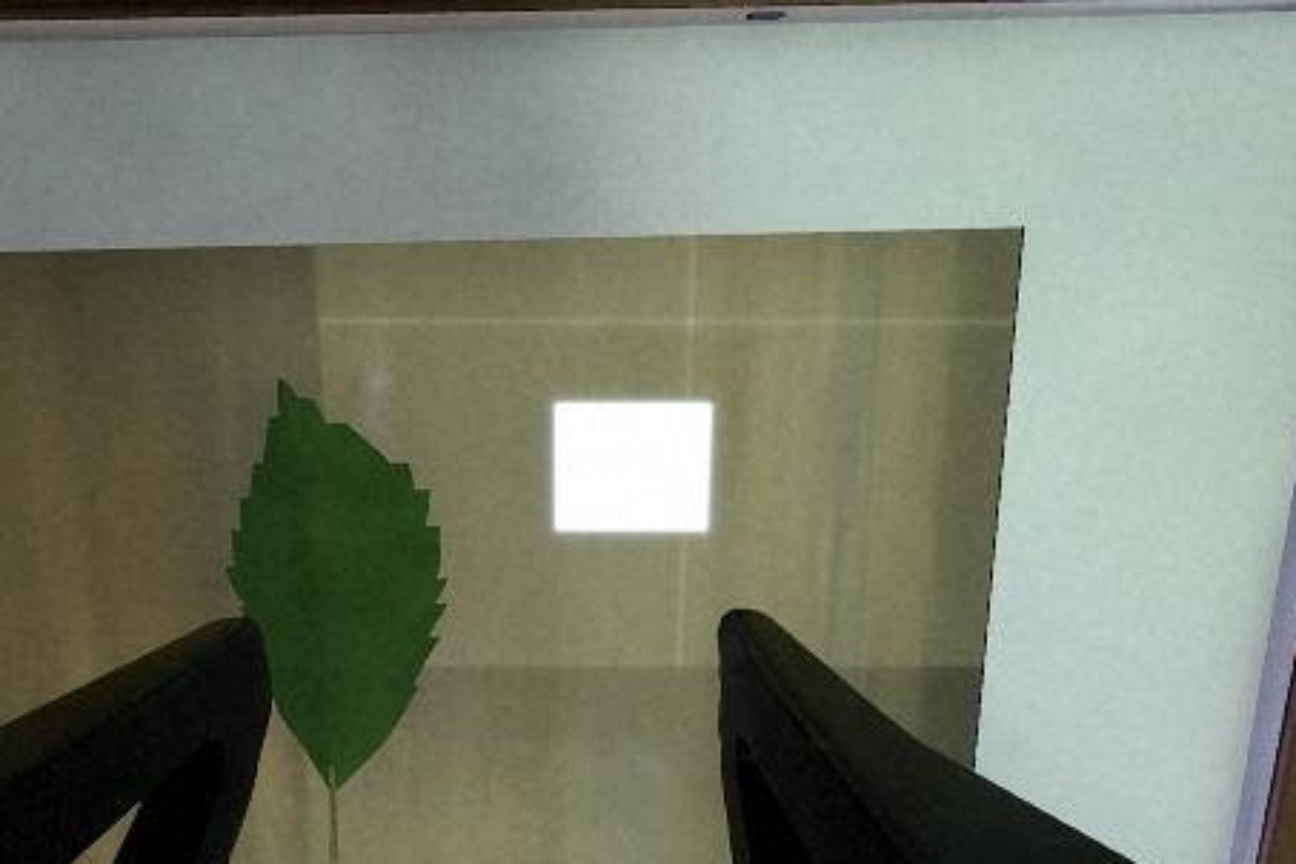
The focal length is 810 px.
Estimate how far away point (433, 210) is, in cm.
13.1
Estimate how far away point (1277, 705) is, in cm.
14.5
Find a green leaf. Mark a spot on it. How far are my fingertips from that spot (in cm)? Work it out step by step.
Where the fingertips would meet: pixel (491, 651), depth ≈ 10.0 cm
Green leaf: pixel (361, 556), depth ≈ 13.6 cm
Forward = object depth − fingertip depth = 13.6 − 10.0 = 3.6 cm
Right of the fingertips ≈ -2.5 cm
Down from the fingertips ≈ -0.7 cm
Straight-line distance = √(forward² + right² + down²) = √(3.6² + (-2.5)² + (-0.7)²) = 4.4 cm
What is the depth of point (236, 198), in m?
0.131
